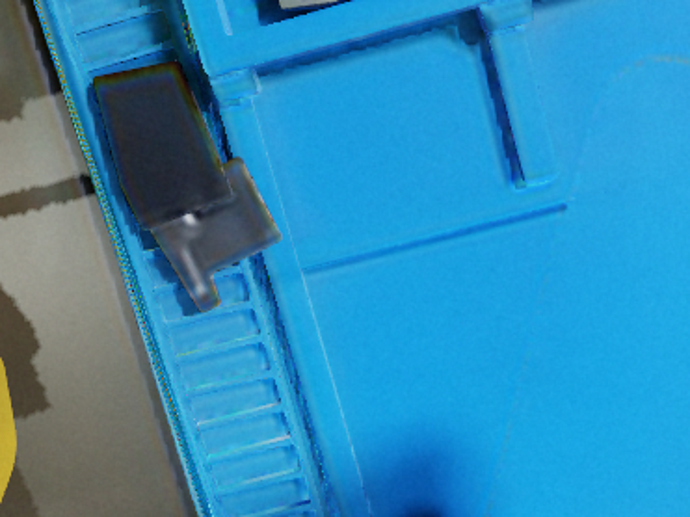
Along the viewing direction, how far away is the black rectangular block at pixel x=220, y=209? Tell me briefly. Maybe 5.3 in.
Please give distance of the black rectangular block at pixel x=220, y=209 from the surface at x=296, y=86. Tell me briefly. 0.9 in
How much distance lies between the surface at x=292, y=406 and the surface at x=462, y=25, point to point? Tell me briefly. ~2.8 in
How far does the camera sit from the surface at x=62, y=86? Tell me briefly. Maybe 5.3 in.
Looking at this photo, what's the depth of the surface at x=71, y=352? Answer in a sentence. The camera is 5.8 in from the surface at x=71, y=352.
